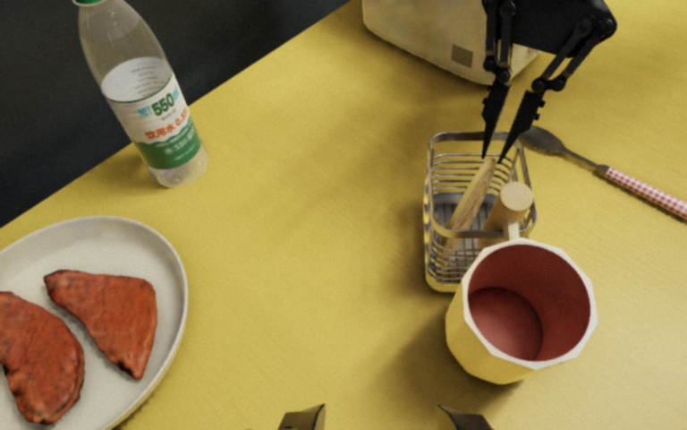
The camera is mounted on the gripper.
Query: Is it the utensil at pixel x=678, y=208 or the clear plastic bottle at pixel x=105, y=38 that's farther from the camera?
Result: The utensil sits farther back.
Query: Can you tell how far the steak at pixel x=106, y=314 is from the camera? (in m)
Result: 0.436 m or so.
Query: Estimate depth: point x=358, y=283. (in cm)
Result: About 45.8 cm from the camera.
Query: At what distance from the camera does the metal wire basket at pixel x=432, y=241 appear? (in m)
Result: Its depth is about 0.389 m.
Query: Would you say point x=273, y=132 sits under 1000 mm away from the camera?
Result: yep
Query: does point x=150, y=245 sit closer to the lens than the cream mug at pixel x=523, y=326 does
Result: nope
